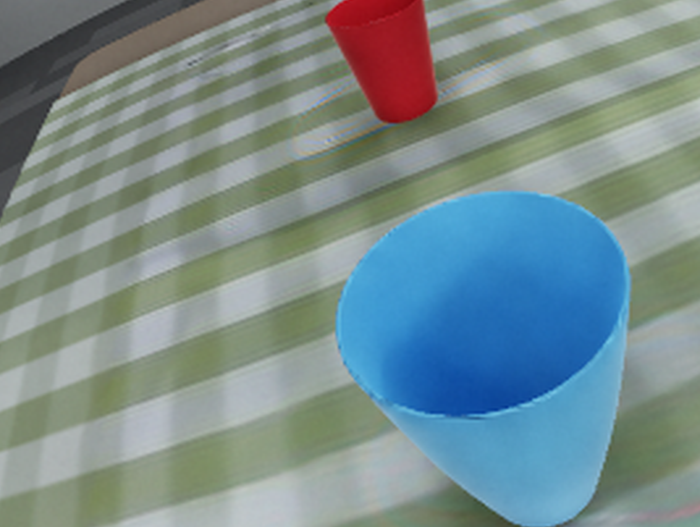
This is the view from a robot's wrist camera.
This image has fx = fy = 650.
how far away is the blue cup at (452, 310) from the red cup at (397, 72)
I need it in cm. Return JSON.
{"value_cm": 24.1}

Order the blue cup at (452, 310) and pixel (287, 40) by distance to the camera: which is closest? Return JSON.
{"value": "blue cup at (452, 310)"}

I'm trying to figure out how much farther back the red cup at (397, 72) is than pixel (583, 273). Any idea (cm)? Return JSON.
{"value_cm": 22.7}

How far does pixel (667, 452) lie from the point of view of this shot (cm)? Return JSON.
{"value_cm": 21.7}

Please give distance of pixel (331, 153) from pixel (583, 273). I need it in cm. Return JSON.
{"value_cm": 28.6}

